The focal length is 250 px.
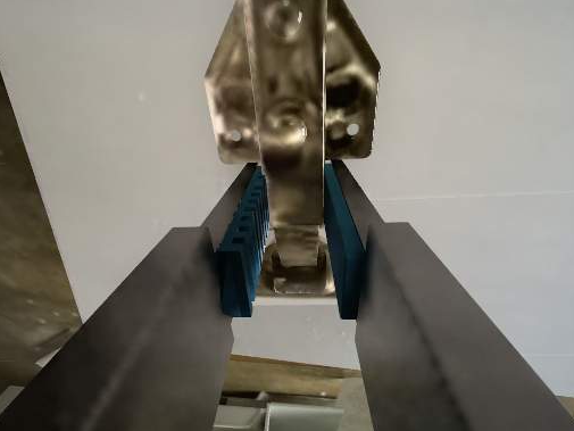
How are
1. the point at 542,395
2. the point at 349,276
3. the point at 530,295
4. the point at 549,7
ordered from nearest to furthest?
the point at 542,395 < the point at 349,276 < the point at 549,7 < the point at 530,295

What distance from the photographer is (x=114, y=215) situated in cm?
15.9

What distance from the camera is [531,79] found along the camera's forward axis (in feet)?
0.381

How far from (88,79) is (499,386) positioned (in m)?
0.174

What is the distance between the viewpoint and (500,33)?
10.9 cm

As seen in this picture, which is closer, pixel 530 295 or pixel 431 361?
pixel 431 361

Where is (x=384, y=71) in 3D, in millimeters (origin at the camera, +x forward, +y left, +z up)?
(117, -45, 67)

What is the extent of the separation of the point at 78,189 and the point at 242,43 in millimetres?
141

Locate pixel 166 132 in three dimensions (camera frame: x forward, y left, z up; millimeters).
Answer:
(135, 64, 44)

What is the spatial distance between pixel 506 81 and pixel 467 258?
101 mm

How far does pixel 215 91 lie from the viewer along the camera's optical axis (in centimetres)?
8.0

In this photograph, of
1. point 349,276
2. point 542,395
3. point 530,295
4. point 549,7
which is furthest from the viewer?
point 530,295

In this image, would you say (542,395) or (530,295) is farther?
(530,295)

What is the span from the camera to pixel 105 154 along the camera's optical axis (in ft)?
0.465

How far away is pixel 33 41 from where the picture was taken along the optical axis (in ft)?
0.389

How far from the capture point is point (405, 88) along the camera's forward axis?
0.120m

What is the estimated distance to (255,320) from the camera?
0.196 m

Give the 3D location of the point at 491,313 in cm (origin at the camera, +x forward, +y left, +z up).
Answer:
(18.2, -14.7, -7.0)

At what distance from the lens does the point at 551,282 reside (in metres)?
0.167

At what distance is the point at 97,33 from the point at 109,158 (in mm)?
59

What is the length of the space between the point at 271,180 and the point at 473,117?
0.376 ft

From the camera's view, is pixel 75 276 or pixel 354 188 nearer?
pixel 354 188
